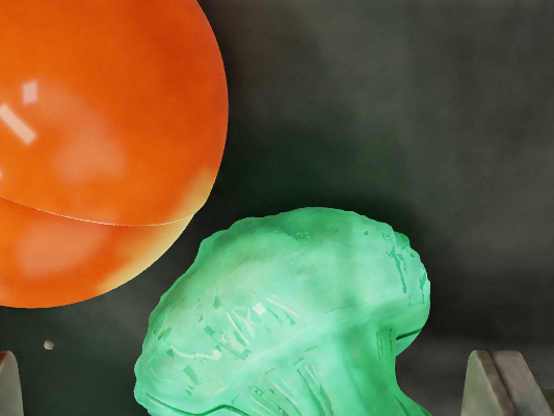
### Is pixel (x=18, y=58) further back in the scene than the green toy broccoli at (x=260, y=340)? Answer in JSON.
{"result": false}

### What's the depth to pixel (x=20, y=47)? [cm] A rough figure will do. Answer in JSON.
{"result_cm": 9}

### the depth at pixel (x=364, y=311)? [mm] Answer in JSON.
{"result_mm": 132}

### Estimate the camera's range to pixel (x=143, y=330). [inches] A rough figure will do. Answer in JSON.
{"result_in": 7}

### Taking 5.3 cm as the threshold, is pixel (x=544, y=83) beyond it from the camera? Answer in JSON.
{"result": true}

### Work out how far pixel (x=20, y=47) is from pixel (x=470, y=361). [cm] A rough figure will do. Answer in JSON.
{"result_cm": 8}

